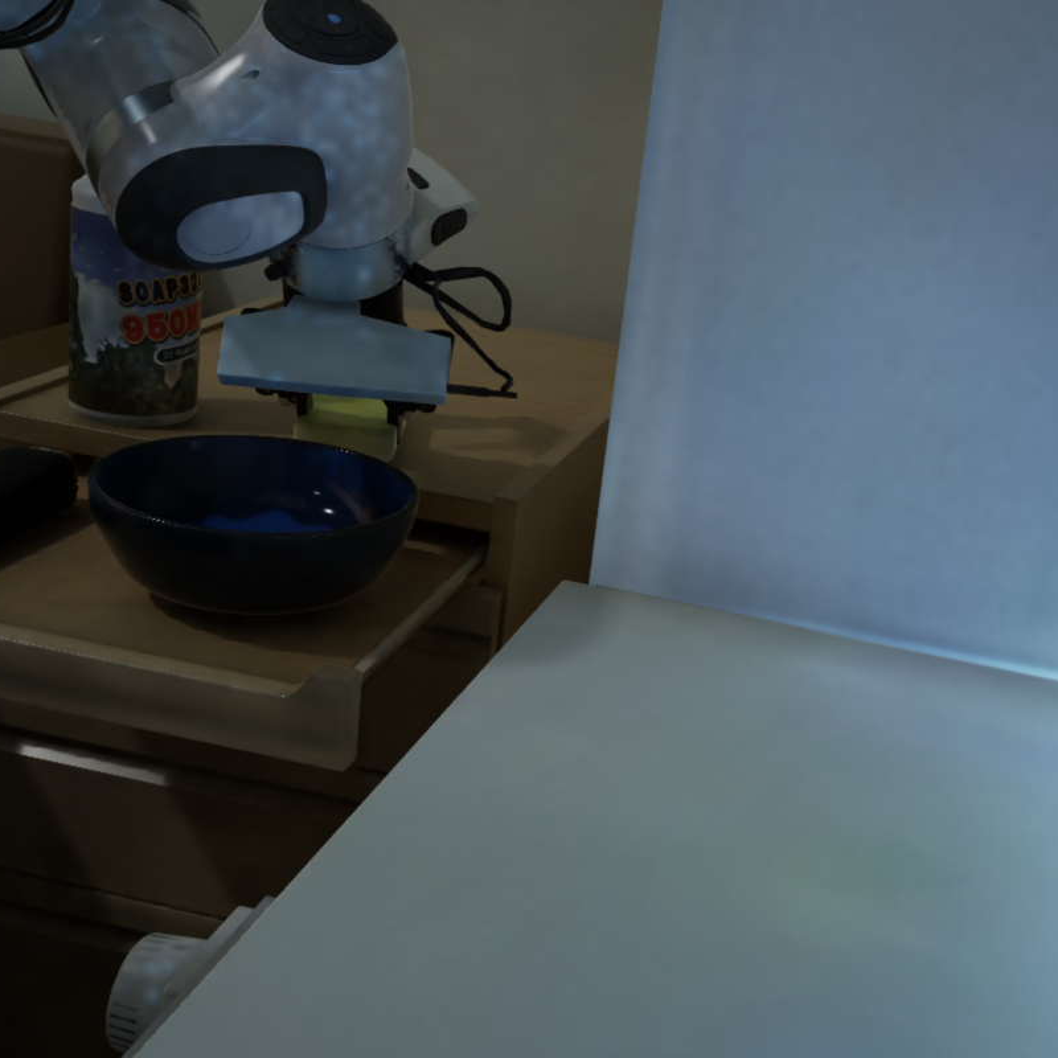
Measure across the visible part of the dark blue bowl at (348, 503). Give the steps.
Physical size ≈ 17.1 cm
Edge pixels: (96, 525), (412, 525)
Apparent size = 412 - 96 = 316 px
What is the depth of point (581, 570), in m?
1.305
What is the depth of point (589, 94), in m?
1.556
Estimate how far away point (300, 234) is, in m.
0.902
